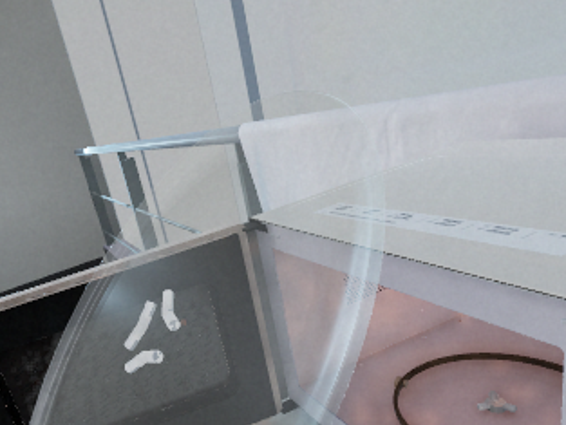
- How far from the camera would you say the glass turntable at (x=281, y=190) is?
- The distance between the lens and the glass turntable at (x=281, y=190) is 187 mm.
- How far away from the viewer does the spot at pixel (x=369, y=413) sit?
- From where the picture was taken, the spot at pixel (x=369, y=413) is about 507 mm away.
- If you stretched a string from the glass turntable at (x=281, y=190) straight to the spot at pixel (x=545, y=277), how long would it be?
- The glass turntable at (x=281, y=190) and the spot at pixel (x=545, y=277) sit about 170 mm from each other.
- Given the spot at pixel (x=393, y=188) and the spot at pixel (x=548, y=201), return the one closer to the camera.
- Measured from the camera, the closer of the spot at pixel (x=393, y=188) and the spot at pixel (x=548, y=201) is the spot at pixel (x=548, y=201).
